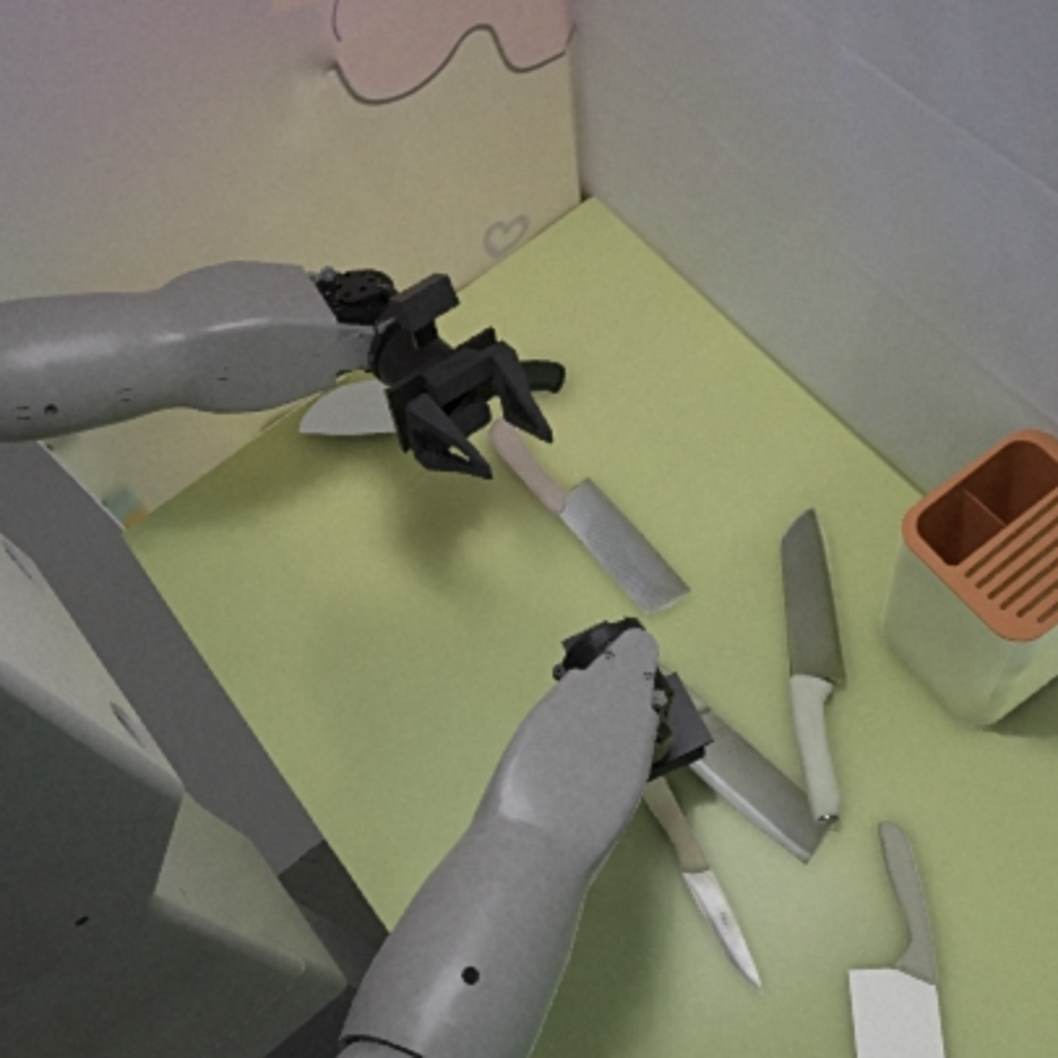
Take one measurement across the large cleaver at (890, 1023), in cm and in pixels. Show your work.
Real size ≈ 6.6 cm
Endpoints: (854, 1027), (940, 1018)
Apparent size = √((940 − 854)² + (1027 − 1018)²) = 86 px
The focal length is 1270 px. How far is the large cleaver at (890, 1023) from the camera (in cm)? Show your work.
Depth = focal length × real size / apparent size = 1270 × 6.6 / 86 = 97.5 cm
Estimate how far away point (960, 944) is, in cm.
101.6
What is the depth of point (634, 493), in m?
1.234
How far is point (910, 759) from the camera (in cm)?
108.3
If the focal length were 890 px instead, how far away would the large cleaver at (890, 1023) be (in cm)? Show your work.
Depth = focal length × real size / apparent size = 890 × 6.6 / 86 = 68.3 cm
